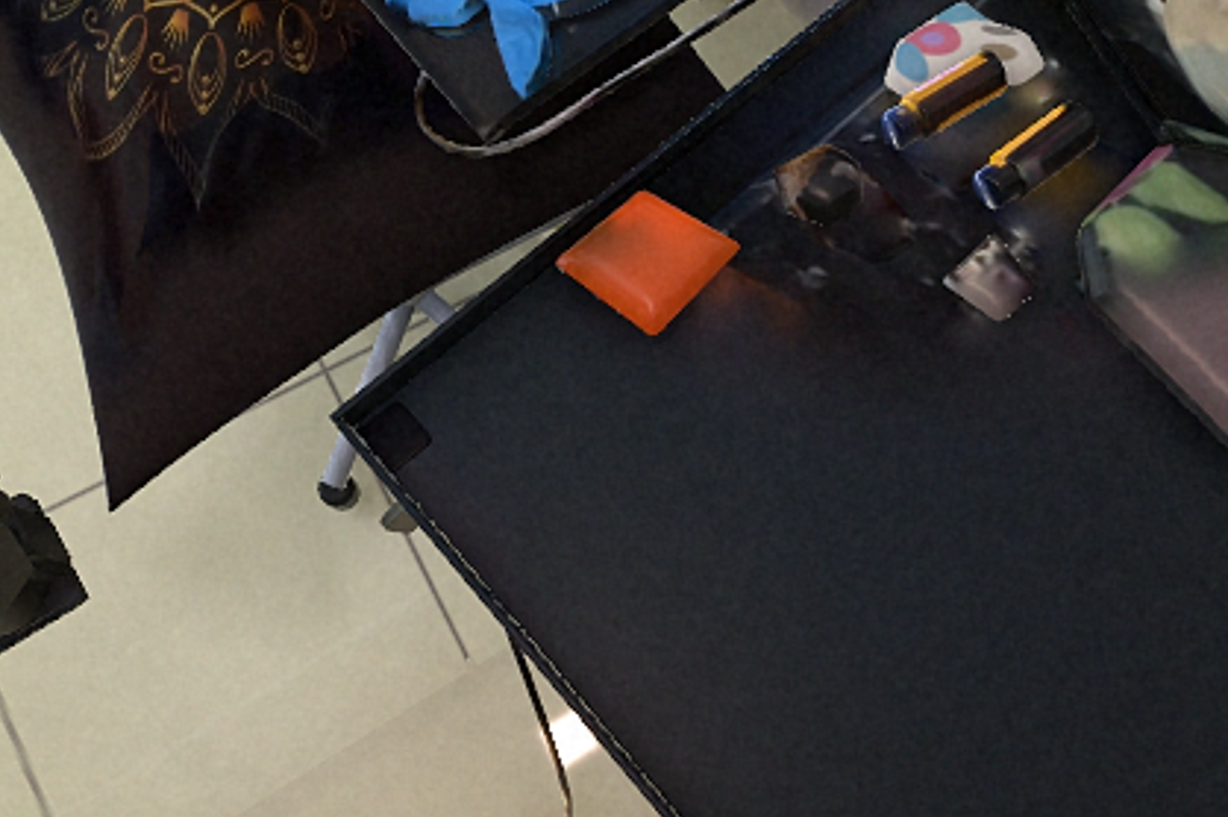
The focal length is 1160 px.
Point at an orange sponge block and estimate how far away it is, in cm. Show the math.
Location: (644, 265)
Opposite edges: (604, 302), (685, 214)
Span in pixels = √((685 − 604)² + (302 − 214)²) = 120 px
True span ≈ 4.8 cm
Distance = focal length × true span / span in pixels = 1160 × 4.8 / 120 = 46.4 cm
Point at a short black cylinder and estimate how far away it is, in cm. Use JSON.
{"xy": [1064, 133], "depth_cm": 46.3}
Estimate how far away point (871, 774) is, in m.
0.442
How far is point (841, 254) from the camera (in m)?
0.481
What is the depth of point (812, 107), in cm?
49.3
